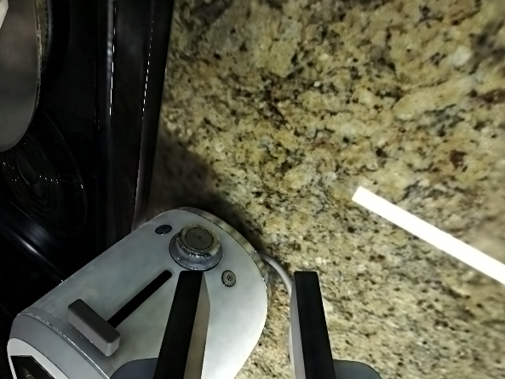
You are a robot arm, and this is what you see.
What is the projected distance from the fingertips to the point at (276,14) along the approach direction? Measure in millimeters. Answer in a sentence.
Along the tool axis, the point at (276,14) sits beyond the tool tip by 207mm.
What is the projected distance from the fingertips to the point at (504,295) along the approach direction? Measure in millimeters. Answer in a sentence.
Along the tool axis, the point at (504,295) sits beyond the tool tip by 73mm.
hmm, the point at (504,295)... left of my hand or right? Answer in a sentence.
Aligning the TCP with the point at (504,295) requires a shift to the right.
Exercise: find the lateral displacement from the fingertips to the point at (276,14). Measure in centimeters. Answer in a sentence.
The TCP must translate sideways to align with the point at (276,14), by 1.7cm to the right.
